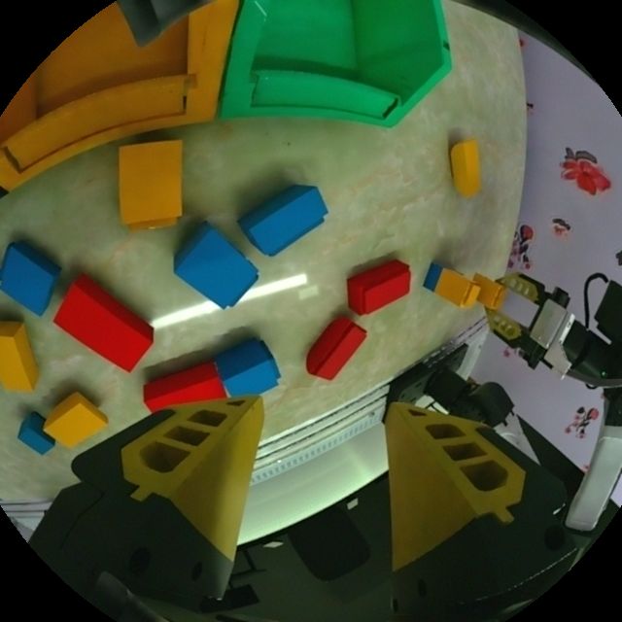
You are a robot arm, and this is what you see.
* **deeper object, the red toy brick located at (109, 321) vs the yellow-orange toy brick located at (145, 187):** The red toy brick
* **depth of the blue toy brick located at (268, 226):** 134 millimeters
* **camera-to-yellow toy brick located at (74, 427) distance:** 123 millimeters
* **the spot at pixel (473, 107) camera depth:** 195 millimeters
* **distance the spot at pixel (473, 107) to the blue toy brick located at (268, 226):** 313 millimeters
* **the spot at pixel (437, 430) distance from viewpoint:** 66 millimeters
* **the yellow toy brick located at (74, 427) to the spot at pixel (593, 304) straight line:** 811 millimeters
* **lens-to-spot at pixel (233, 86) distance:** 75 millimeters
